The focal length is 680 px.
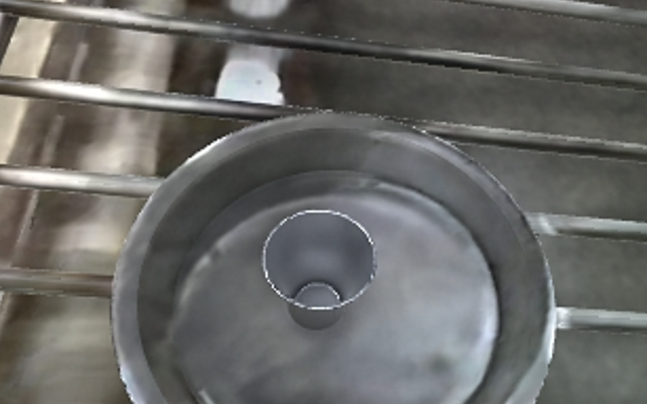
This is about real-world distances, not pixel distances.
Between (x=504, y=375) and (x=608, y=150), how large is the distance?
22.8 cm

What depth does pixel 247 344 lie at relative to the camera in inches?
17.11

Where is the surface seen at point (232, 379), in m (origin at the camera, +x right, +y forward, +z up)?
(-0.052, 0.422, -0.108)

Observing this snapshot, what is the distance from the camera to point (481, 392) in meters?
0.417

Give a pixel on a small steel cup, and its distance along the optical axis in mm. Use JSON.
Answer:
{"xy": [308, 257], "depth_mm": 431}

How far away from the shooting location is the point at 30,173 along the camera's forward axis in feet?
1.630

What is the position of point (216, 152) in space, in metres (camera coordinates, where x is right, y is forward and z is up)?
(-0.068, 0.470, 0.033)

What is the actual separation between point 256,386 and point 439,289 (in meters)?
0.135

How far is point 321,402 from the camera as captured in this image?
1.364 feet

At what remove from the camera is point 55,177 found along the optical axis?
0.496 meters

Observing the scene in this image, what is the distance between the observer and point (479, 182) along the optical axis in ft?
1.532

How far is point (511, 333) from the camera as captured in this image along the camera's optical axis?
428 millimetres

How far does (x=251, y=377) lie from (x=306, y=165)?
157mm

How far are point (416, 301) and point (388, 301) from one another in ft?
0.061

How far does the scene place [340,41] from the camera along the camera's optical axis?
22.57 inches
